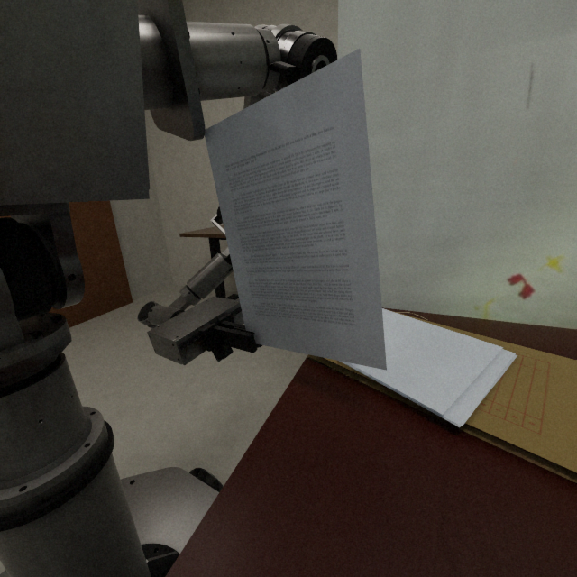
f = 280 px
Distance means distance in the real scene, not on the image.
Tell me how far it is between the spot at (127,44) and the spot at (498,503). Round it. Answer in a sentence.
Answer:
The distance from the spot at (127,44) to the spot at (498,503) is 52cm.
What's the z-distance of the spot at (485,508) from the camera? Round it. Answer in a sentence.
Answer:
The range from the camera to the spot at (485,508) is 24cm.
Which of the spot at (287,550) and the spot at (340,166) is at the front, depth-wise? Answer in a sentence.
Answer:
Of the spot at (340,166) and the spot at (287,550), the one nearer the lens is the spot at (287,550).
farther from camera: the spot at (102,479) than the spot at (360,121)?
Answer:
Yes
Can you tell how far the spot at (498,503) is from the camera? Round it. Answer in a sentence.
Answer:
In this image, the depth of the spot at (498,503) is roughly 24cm.
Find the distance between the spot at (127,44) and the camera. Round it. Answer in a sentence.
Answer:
In camera coordinates, the spot at (127,44) has a depth of 26cm.
